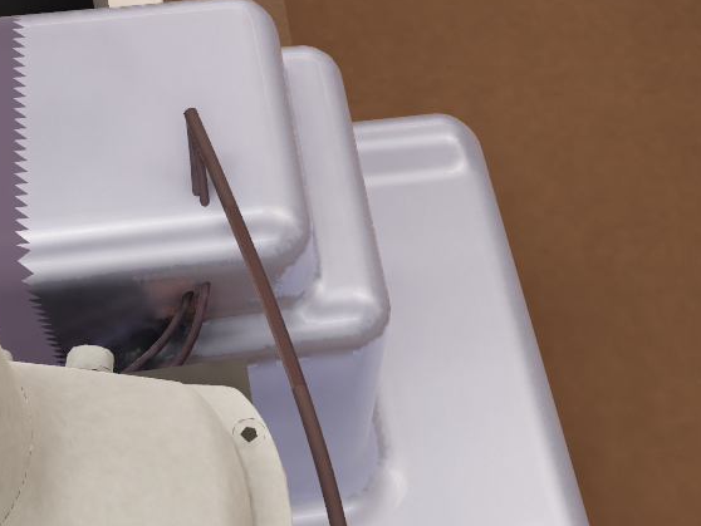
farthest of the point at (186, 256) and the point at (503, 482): The point at (503, 482)
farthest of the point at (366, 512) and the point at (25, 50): The point at (366, 512)
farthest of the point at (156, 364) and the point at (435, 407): The point at (435, 407)
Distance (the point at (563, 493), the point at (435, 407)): 135 millimetres
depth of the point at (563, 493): 923 millimetres
